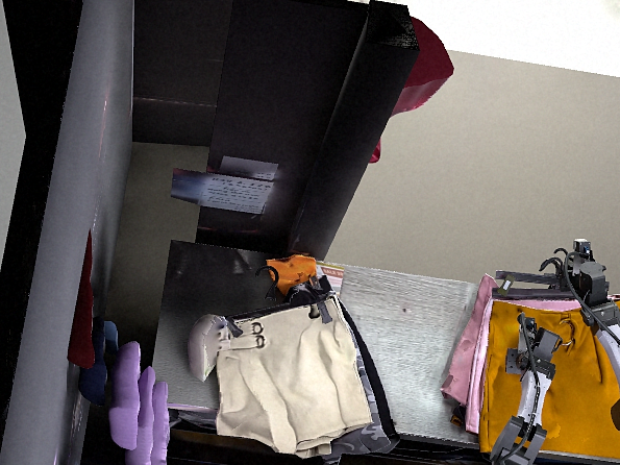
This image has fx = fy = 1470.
If you stretched a string from the black garment at (381, 394) straight to the dark plastic hangers at (513, 275), how long would it be in m? Reply in plain English.
Answer: Roughly 0.47 m in a straight line.
i need the depth for the black garment at (381, 394)
I need it in m. Reply in plain English.
Answer: Its depth is about 3.84 m.
I want to know how far the dark plastic hangers at (513, 275) is from the camera. I need it in m. Reply in plain English.
Answer: 3.88 m, roughly.
Give me the direct distance from the spot at pixel (54, 228) to the lilac garment at (147, 423). I need it in m. Reply in plain English.
Answer: It comes to 0.96 m.
How much farther off is the lilac garment at (147, 423) than the spot at pixel (26, 246) in m? Reply in plain English.
Answer: Just about 1.06 m.
Compare the depth of the black clip hanger at (284, 307) and the spot at pixel (401, 122). Which is farther? Reply in plain English.
Answer: My answer is the spot at pixel (401, 122).
